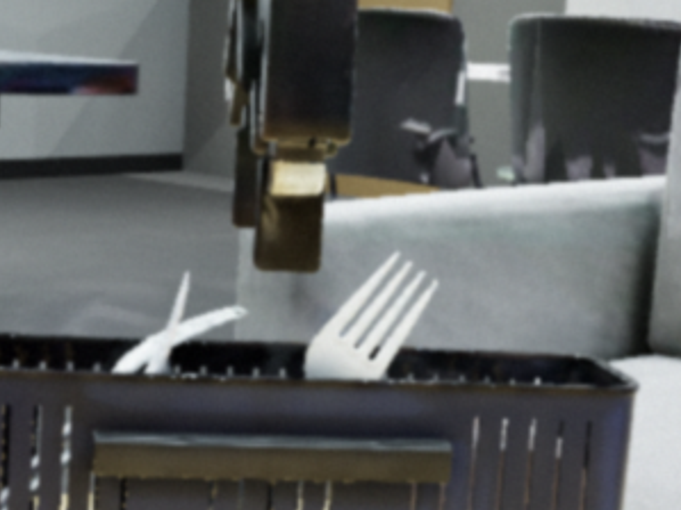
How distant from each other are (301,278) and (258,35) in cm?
85.4

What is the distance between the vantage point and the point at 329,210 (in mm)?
1395

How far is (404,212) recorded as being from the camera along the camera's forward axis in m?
1.44

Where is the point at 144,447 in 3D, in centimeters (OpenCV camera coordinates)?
(-6.5, 6.4, 48.9)

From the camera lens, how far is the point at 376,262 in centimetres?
142.0

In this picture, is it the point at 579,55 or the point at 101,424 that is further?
the point at 579,55

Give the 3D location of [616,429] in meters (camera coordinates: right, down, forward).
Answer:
(0.095, 0.060, 0.527)

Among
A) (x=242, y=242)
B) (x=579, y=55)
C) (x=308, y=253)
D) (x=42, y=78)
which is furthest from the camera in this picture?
(x=579, y=55)

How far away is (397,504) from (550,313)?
114.2cm

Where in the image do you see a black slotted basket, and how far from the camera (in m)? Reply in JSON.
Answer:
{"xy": [386, 440], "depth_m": 0.508}

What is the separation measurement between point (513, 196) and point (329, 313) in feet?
0.98

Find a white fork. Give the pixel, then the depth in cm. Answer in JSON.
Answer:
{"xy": [347, 363], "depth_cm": 50.9}

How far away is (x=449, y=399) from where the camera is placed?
51.4 centimetres

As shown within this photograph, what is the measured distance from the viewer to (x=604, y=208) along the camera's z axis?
169.1 centimetres

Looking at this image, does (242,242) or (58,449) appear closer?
(58,449)

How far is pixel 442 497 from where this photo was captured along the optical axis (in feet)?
1.73

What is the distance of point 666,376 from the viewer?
1621 millimetres

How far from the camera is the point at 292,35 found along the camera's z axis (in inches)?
17.59

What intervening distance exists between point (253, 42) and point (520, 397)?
0.15 metres
